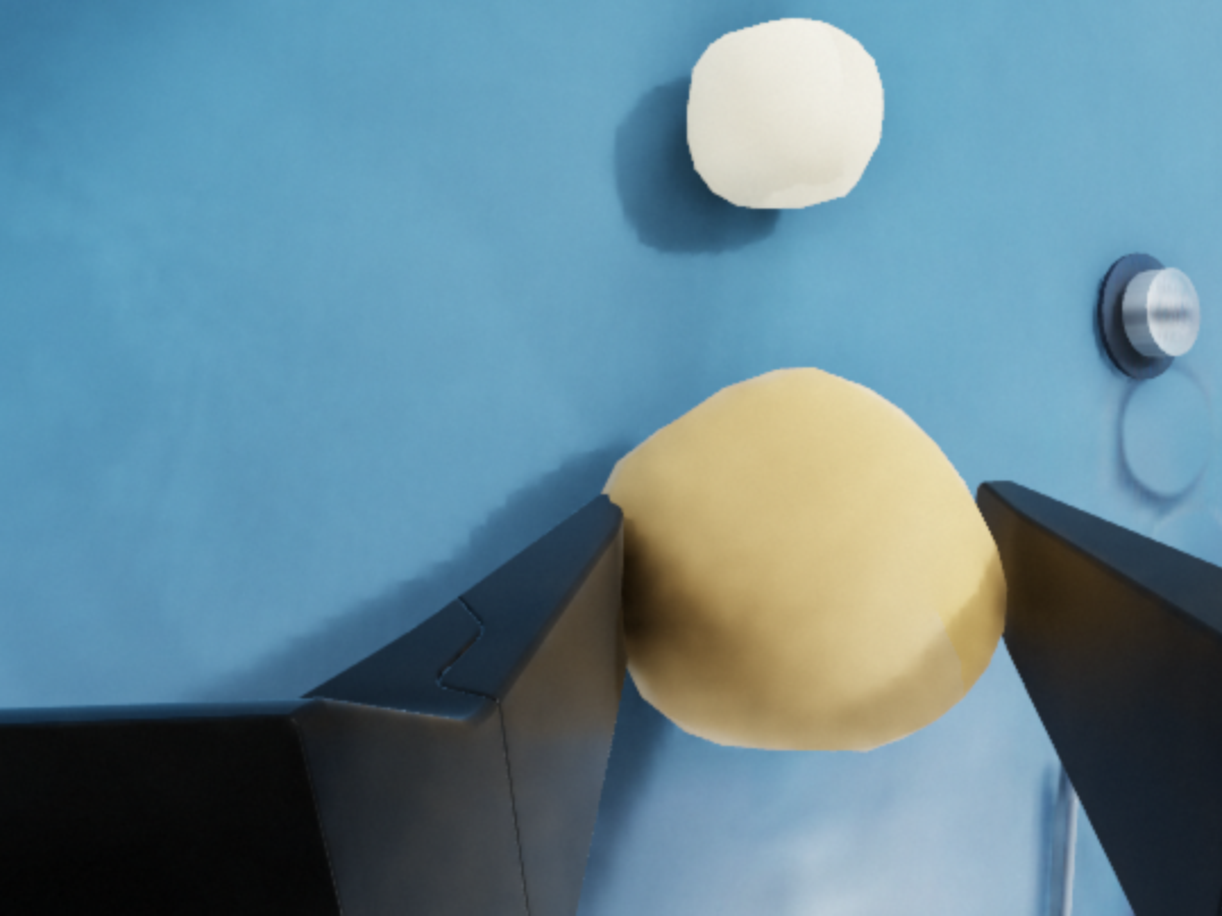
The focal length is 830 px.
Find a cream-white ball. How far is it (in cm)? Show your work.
Location: (753, 91)
Edges: (687, 113), (881, 113)
Span in pixels = 881 - 687 = 194 px
Physical span ≈ 3.0 cm
Depth = focal length × physical span / span in pixels = 830 × 3.0 / 194 = 12.8 cm
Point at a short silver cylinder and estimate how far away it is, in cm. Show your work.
Location: (1173, 302)
Edges: (1160, 270), (1160, 355)
Span in pixels = 355 - 270 = 85 px
Physical span ≈ 1.9 cm
Depth = focal length × physical span / span in pixels = 830 × 1.9 / 85 = 18.6 cm
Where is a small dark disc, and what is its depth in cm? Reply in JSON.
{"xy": [1112, 318], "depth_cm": 19.0}
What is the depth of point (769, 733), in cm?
8.9
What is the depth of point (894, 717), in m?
0.09
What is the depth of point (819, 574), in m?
0.08
